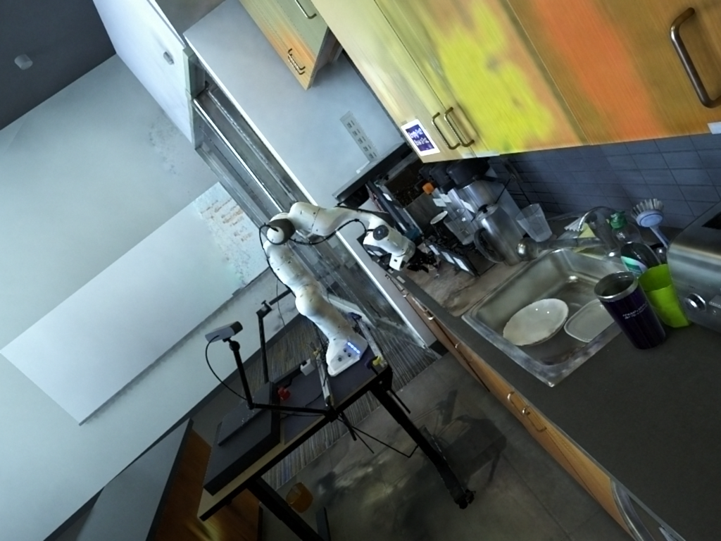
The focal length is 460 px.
[request] Tell me how far into the scene the metal coffee pot at (503, 243) sits, measured from the camera.
[reply] 5.2 ft
[request] Work out how far the translucent tumbler at (537, 230) is from the camera's viewpoint.
[reply] 5.3 ft
[request] I want to know how far the surface at (428, 199) is from the camera.
[reply] 7.1 ft
[request] The purple cup at (631, 308) is less than 2 ft from camera, true?
[reply] no
[request] Tell me the distance from the viewpoint to the white dish at (541, 322).
[reply] 4.9 ft
[request] Along the viewing direction, how far away is the surface at (548, 23)?
[reply] 2.2 ft
[request] Tell me the distance between the white dish at (541, 322) and the metal coffee pot at (503, 243).
[reply] 1.0 ft
